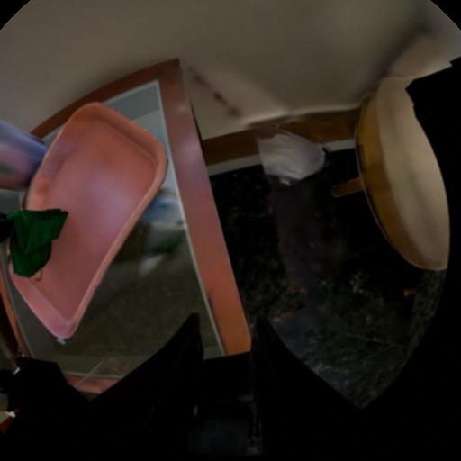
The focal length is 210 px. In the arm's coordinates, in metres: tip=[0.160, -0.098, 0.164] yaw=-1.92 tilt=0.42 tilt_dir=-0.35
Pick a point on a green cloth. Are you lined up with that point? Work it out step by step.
Green cloth: pixel (30, 255)
Spot straight below the gripper: (228, 264)
Gap right in the picture ≈ -0.312 m
Gap up in the picture ≈ 0.007 m
Picture right, in the arm's axes = (cos(yaw), sin(yaw)) = (cos(-1.92), sin(-1.92)) = (-0.342, -0.940)
Picture up, in the arm's axes = (-sin(yaw), cos(yaw)) = (0.940, -0.342)
Move = gap right · picture right + gap up · picture up = -0.312 · (-0.342, -0.940) + 0.007 · (0.940, -0.342) = (0.113, 0.291) m
Goal = tip + move = (0.160, -0.098) + (0.113, 0.291) = (0.273, 0.193) m
Distance to move = √(0.113² + 0.291²) = 0.312 m
Lined up (within 0.02 m)? 0.312 ≥ 0.02, so no
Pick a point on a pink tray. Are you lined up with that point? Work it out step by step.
Pink tray: pixel (110, 181)
Spot straight below the gripper: (228, 264)
Gap right in the picture ≈ -0.185 m
Gap up in the picture ≈ 0.122 m
Picture right, in the arm's axes = (cos(yaw), sin(yaw)) = (cos(-1.92), sin(-1.92)) = (-0.342, -0.940)
Picture up, in the arm's axes = (-sin(yaw), cos(yaw)) = (0.940, -0.342)
Move = gap right · picture right + gap up · picture up = -0.185 · (-0.342, -0.940) + 0.122 · (0.940, -0.342) = (0.178, 0.132) m
Goal = tip + move = (0.160, -0.098) + (0.178, 0.132) = (0.338, 0.034) m
Distance to move = √(0.178² + 0.132²) = 0.222 m
Lined up (within 0.02 m)? 0.222 ≥ 0.02, so no
